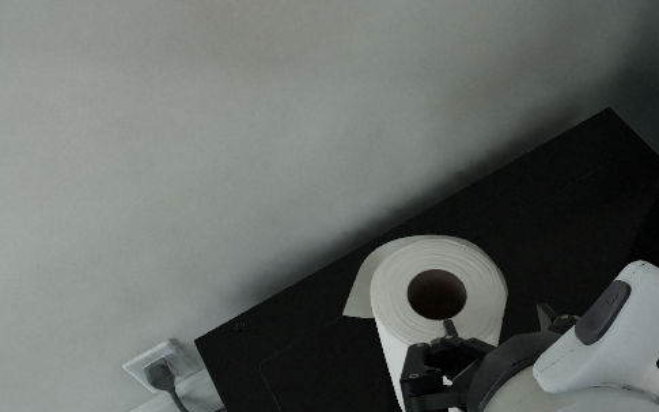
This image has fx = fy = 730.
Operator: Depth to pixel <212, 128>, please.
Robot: Maybe 69.2 cm.
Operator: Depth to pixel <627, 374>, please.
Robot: Maybe 28.4 cm.
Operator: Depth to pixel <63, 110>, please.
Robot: Maybe 59.2 cm.
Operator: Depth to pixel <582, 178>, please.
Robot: Maybe 89.6 cm.
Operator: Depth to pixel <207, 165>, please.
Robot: Maybe 72.7 cm.
